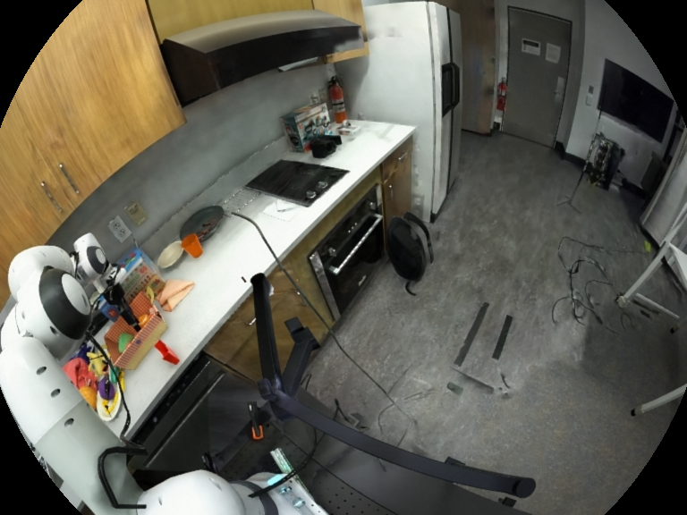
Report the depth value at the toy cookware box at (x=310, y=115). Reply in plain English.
In this image, the depth of the toy cookware box at (x=310, y=115) is roughly 130.2 centimetres.
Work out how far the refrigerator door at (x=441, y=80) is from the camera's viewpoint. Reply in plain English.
In camera coordinates, the refrigerator door at (x=441, y=80) has a depth of 119.6 centimetres.
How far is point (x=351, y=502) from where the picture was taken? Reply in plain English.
Along the camera's viewing axis, point (x=351, y=502) is 38.9 centimetres out.
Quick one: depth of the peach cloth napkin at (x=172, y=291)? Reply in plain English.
From where the picture was taken, the peach cloth napkin at (x=172, y=291) is about 80.5 centimetres away.
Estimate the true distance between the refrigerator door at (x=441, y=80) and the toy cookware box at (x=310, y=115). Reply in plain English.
The distance from the refrigerator door at (x=441, y=80) to the toy cookware box at (x=310, y=115) is 83.1 centimetres.
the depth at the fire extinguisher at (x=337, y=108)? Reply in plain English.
The camera sees the fire extinguisher at (x=337, y=108) at a depth of 159.0 centimetres.
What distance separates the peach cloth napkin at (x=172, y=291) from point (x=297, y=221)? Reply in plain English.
The vector from the peach cloth napkin at (x=172, y=291) to point (x=297, y=221) has a length of 57.1 centimetres.
